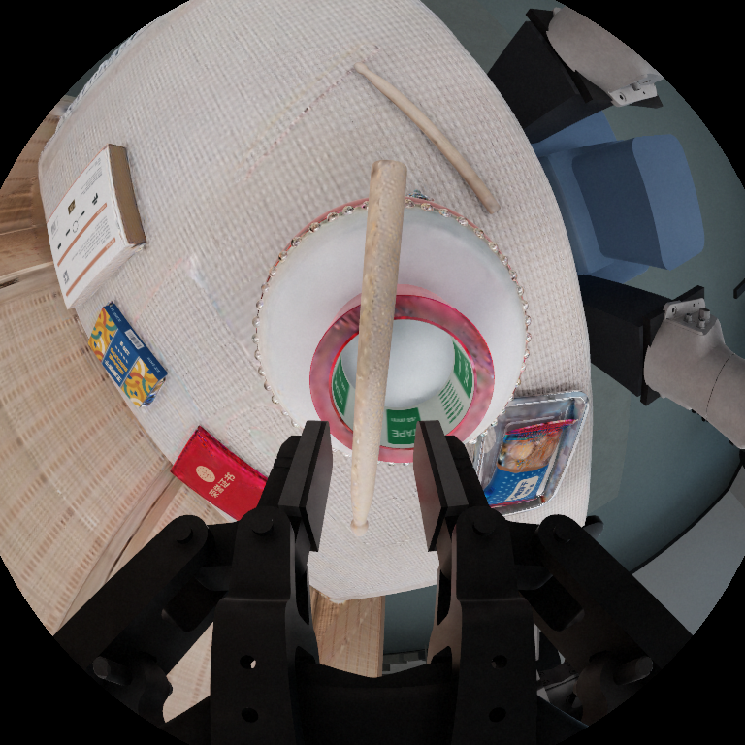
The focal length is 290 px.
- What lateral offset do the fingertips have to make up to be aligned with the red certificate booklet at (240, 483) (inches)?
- 9 inches to the left
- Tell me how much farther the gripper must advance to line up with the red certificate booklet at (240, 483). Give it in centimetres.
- 22 centimetres
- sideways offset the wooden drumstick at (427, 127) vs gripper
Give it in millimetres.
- 56 millimetres to the right
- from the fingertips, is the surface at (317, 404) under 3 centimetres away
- No
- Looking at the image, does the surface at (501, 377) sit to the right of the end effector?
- Yes
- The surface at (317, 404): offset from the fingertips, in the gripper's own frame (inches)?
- 1 inch to the left, then 1 inch down, then 3 inches forward
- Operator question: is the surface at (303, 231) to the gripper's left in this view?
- Yes
